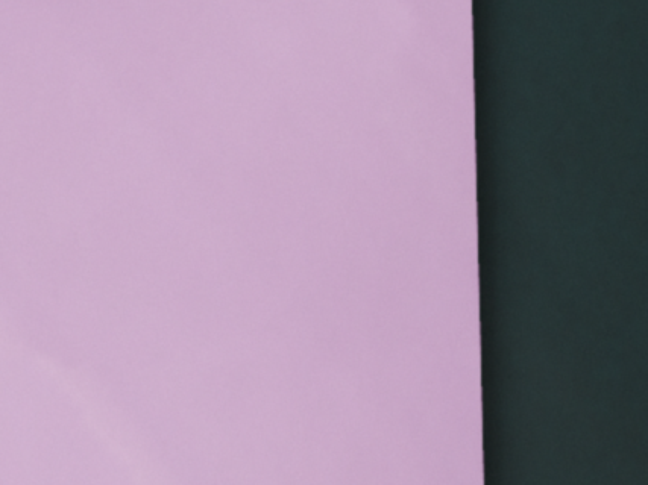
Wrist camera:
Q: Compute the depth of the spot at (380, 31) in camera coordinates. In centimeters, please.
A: about 25.9 centimetres
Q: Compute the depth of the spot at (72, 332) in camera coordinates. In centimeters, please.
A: about 23.3 centimetres
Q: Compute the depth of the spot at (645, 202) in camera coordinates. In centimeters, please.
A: about 28.3 centimetres
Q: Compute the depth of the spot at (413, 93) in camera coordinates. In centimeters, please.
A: about 26.0 centimetres
